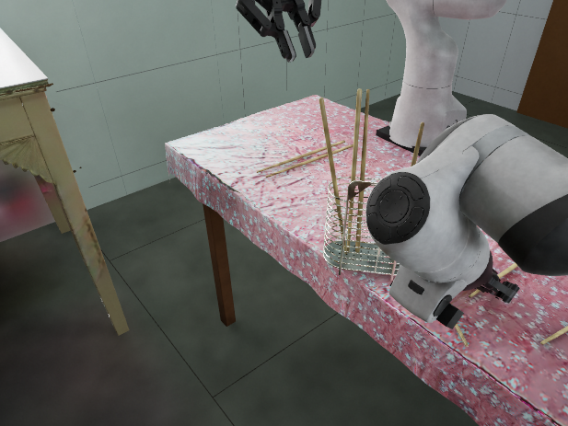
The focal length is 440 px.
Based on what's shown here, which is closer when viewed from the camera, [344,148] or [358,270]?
[358,270]

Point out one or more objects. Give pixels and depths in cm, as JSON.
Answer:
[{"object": "silver wire utensil holder", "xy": [371, 250], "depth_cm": 75.3}]

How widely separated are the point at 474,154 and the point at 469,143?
0.046ft

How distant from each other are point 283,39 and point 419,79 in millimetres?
483

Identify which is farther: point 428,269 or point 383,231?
point 428,269

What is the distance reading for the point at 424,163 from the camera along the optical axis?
0.42 m

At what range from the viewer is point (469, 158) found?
410 mm

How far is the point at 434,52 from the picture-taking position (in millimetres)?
955

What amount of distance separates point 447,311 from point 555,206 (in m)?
0.21

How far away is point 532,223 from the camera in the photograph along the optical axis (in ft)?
1.20

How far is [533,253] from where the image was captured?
0.37 m

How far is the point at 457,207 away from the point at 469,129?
0.08 meters

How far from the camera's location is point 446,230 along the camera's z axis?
0.41m

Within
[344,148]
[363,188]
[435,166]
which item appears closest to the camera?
[435,166]

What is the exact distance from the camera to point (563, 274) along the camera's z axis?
1.246 ft

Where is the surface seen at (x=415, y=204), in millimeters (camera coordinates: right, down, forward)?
(121, -7, 398)

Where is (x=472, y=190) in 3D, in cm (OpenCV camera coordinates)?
(17.9, -2.0, 41.3)

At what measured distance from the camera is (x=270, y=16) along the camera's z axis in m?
0.64
